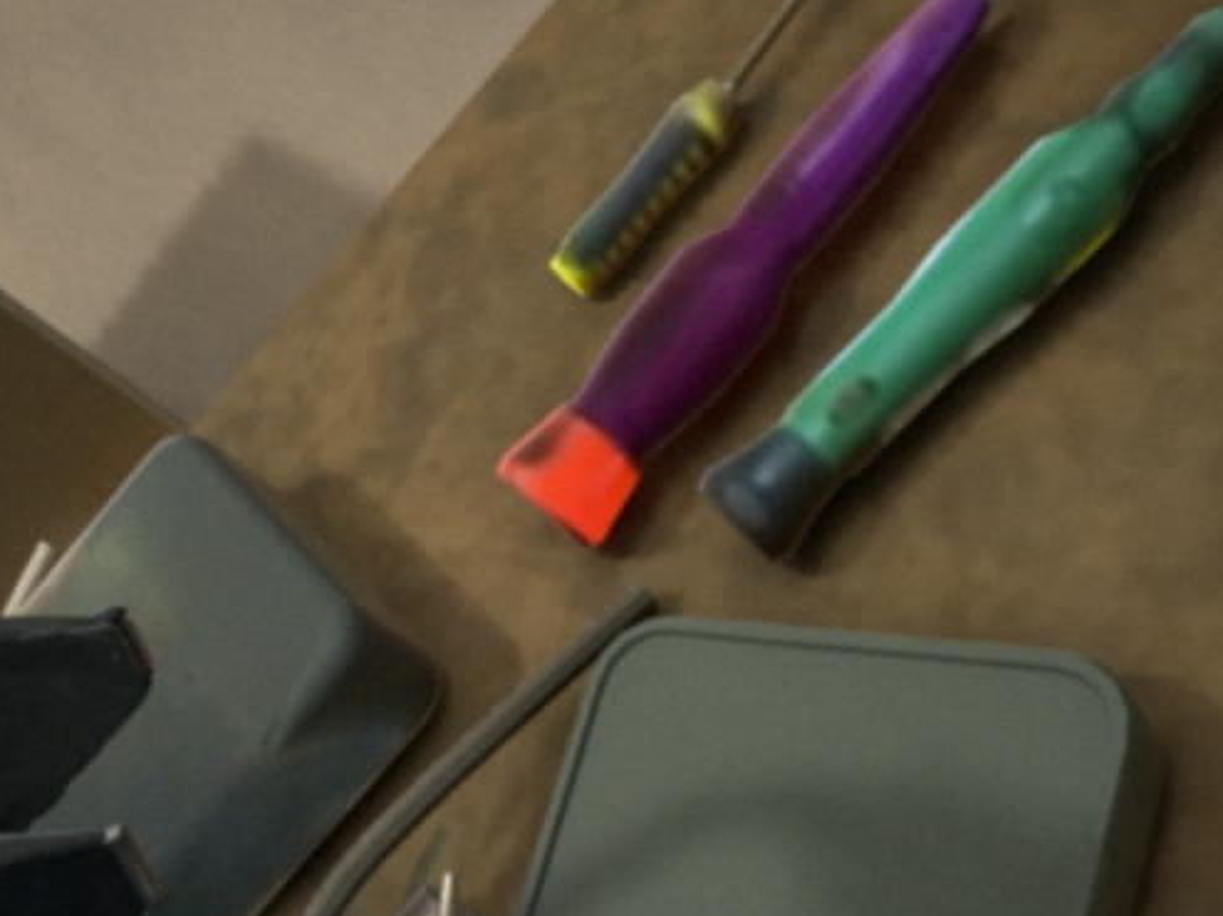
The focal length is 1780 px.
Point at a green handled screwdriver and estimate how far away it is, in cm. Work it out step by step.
Position in the image: (763, 498)
Edges: (1027, 152), (1109, 234)
Apparent size = sqrt((1109 - 1027)**2 + (234 - 152)**2) = 116 px
Physical size ~ 1.6 cm
Distance = focal length * physical size / apparent size = 1780 * 1.6 / 116 = 24.6 cm
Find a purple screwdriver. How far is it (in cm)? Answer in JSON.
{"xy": [741, 293], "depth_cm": 26.9}
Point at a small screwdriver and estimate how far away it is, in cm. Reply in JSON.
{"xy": [706, 117], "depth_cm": 29.6}
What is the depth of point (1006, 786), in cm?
21.8
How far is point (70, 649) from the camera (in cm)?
14.9
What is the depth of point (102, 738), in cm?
15.1
